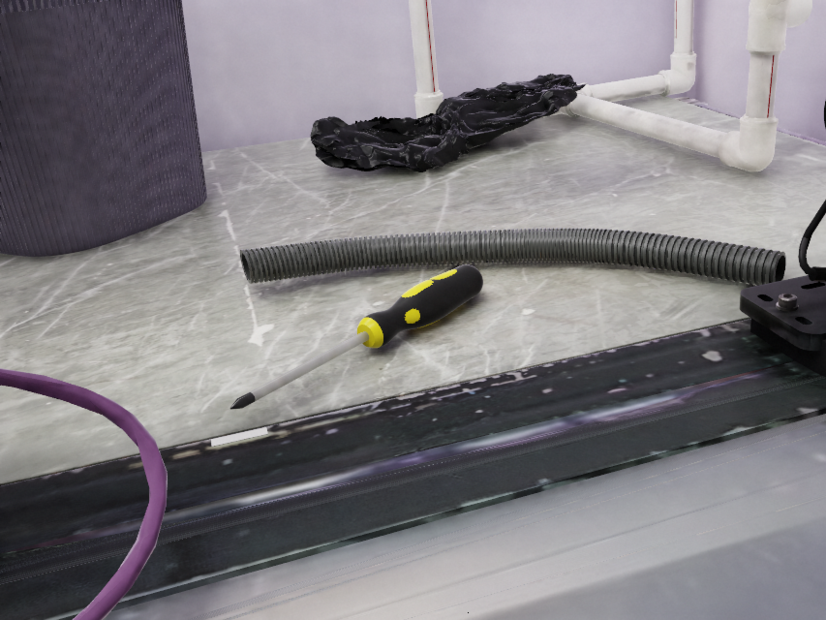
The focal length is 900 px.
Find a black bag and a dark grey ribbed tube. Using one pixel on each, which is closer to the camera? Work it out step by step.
Black bag: at (359, 139), depth: about 95.4 cm
Dark grey ribbed tube: at (390, 248), depth: about 67.0 cm
Depths: 67.0 < 95.4
Closer to the camera: dark grey ribbed tube
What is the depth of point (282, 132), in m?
1.124
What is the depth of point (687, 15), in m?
1.182
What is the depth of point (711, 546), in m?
0.367
